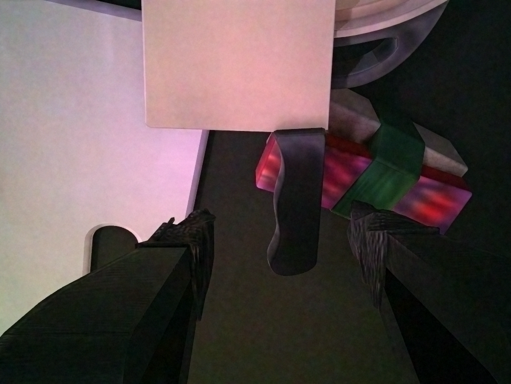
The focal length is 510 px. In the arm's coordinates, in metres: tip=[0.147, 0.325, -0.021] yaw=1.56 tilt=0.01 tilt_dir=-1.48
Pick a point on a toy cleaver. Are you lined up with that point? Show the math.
Toy cleaver: pixel (197, 58)
Where the gripper would land: (280, 201)
Offset right in the picture ≈ -0.021 m
Offset up in the picture ≈ 0.044 m
Picture right, in the arm's axes = (cos(yaw), sin(yaw)) = (cos(1.56), sin(1.56)) = (0.011, 1.000)
Picture up, in the arm's axes = (-sin(yaw), cos(yaw)) = (-1.000, 0.011)
Move = offset right × picture right + offset up × picture up = -0.021 × (0.011, 1.000) + 0.044 × (-1.000, 0.011) = (-0.044, -0.021) m
Goal = tip + move = (0.147, 0.325) + (-0.044, -0.021) = (0.103, 0.304) m
Distance to move = √((-0.044)² + (-0.021)²) = 0.049 m
Lined up (within 0.02 m)? 0.049 ≥ 0.02, so no
